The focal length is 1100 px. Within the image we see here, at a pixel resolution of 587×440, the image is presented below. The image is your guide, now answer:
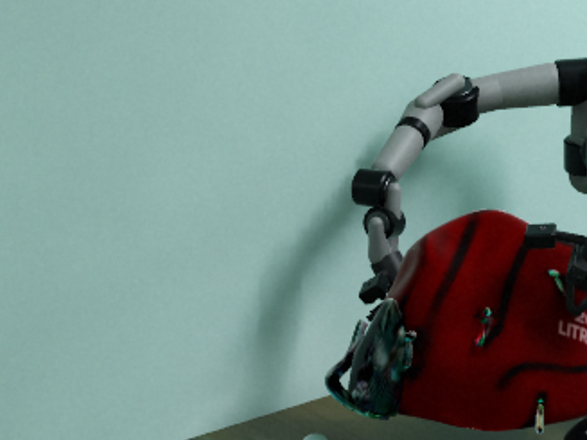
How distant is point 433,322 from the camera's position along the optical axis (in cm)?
157.9

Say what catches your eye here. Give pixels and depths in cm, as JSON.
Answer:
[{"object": "red backpack", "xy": [451, 299], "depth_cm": 158.3}]

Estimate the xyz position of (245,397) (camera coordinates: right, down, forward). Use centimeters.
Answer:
(-8.6, 31.5, 195.0)

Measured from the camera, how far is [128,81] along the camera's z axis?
5.769 ft

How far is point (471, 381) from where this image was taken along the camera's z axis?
1.54m

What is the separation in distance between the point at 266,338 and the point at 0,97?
0.63 metres

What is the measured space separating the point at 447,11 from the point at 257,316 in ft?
2.27

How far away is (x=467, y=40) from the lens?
2.13 metres

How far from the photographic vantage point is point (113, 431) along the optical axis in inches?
71.57

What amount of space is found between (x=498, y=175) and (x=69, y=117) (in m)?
0.92

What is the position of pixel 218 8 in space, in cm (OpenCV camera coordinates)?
(-12.5, -35.3, 183.0)

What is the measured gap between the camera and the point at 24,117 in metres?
1.67

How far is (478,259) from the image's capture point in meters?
1.62

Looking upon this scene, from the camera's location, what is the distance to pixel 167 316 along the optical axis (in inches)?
72.71

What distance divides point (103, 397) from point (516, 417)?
681mm
